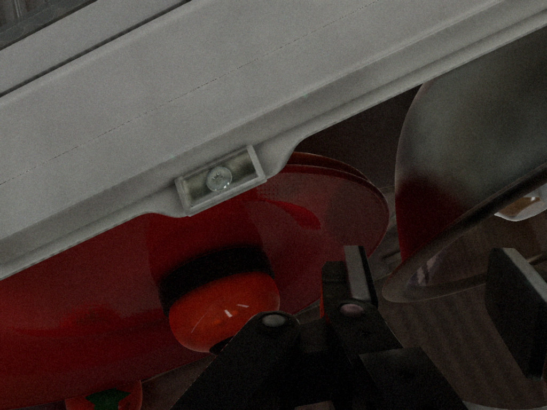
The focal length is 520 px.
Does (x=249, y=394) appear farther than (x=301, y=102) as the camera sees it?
No

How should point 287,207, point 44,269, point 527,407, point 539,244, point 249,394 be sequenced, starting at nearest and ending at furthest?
point 249,394 → point 44,269 → point 287,207 → point 539,244 → point 527,407

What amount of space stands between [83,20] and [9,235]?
6.6cm

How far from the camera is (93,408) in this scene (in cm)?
35.7

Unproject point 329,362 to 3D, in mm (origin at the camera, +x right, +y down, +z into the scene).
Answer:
(12, 35, 116)

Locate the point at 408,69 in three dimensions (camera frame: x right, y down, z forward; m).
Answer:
(0.034, -0.035, 0.133)

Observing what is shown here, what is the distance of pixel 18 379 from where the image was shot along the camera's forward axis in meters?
0.296

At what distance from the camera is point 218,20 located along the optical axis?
0.461ft

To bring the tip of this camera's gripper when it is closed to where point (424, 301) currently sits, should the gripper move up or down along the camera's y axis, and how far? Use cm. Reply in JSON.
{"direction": "down", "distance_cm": 4.8}

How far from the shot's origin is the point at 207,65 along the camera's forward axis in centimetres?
13.6

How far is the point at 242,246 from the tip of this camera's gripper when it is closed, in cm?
13.3

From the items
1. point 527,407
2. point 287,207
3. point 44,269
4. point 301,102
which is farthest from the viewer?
point 527,407

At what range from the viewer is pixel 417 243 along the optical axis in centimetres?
18.5

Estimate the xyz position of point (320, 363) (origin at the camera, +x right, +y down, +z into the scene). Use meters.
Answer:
(0.011, 0.035, 0.116)

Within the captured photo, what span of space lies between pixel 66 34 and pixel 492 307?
151 mm

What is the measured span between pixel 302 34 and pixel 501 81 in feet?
0.228

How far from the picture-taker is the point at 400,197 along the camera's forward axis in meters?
0.204

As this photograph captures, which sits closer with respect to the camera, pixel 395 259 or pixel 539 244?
pixel 539 244

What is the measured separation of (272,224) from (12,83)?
0.154m

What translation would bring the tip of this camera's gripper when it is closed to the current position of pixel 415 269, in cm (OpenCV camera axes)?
(0.2, -0.1, 1.2)

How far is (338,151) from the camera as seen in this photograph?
0.837 feet

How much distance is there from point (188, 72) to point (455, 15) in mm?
68

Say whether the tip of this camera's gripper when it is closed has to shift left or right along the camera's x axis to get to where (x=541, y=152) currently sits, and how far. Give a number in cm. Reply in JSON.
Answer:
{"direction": "right", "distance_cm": 2.6}

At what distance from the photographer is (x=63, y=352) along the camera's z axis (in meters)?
0.315

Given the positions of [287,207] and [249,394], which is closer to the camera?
[249,394]

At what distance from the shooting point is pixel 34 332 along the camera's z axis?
28.7 centimetres

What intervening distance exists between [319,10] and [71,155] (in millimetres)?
75
